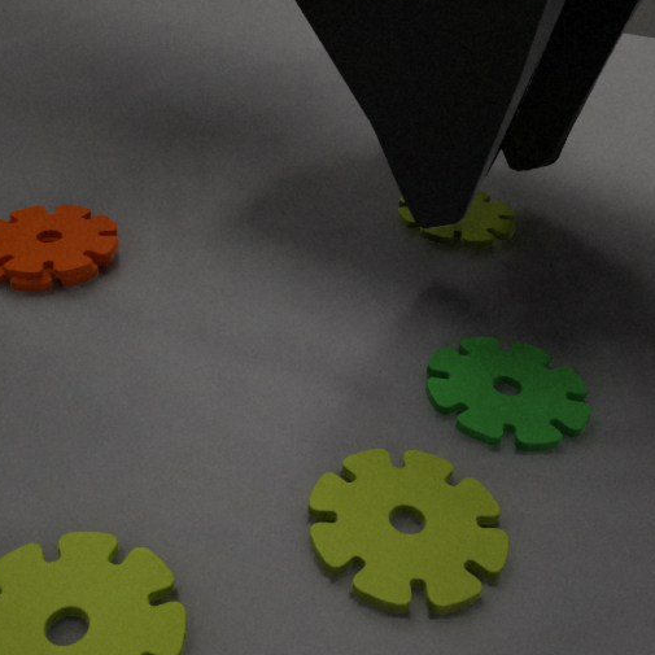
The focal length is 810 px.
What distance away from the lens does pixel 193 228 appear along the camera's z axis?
0.207 metres

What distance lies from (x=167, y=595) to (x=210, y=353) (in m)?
0.057

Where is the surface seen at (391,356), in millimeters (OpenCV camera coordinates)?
(13, 6, 171)

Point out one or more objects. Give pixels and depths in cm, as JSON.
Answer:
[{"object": "green snowflake block", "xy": [560, 406], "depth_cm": 15.8}, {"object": "yellow-green snowflake block", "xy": [127, 616], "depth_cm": 11.3}, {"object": "yellow snowflake block", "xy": [449, 550], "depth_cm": 12.8}]

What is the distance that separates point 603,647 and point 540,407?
4.8 cm

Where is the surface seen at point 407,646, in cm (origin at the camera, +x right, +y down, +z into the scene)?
(1.1, 4.5, 11.7)

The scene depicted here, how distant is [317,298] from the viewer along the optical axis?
18.5 centimetres

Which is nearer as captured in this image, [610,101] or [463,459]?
[463,459]

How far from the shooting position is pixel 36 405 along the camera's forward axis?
14.9cm

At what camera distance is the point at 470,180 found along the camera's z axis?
180 millimetres

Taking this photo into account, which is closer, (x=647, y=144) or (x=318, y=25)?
(x=318, y=25)

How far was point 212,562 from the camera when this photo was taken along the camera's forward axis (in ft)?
0.409

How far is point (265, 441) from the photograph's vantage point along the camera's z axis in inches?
5.78

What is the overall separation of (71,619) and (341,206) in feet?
0.451

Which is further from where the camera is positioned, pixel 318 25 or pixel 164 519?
pixel 318 25

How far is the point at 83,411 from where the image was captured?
5.85 inches

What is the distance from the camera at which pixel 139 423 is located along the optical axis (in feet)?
0.484

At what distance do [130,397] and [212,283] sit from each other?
0.140 feet
